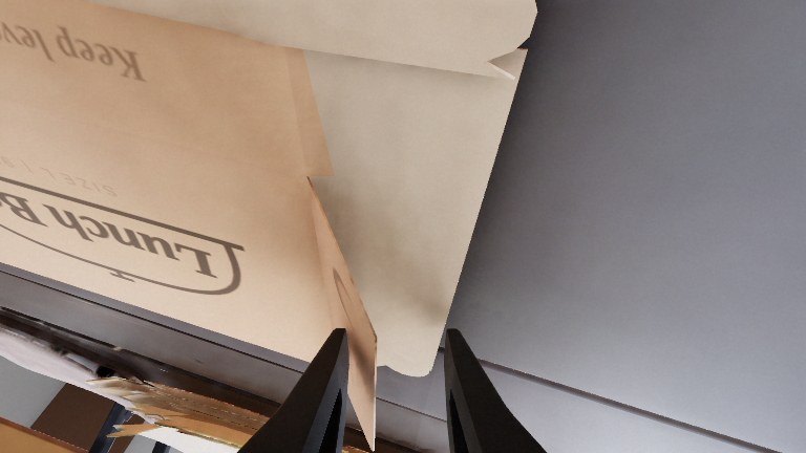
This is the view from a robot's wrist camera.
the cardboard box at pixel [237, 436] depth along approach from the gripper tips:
84 mm
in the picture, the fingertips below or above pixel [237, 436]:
Above
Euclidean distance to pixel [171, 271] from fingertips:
96 mm
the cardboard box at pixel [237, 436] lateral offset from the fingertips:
Left: 120 mm
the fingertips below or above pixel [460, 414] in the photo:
Above
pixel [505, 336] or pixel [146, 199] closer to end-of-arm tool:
Pixel [505, 336]
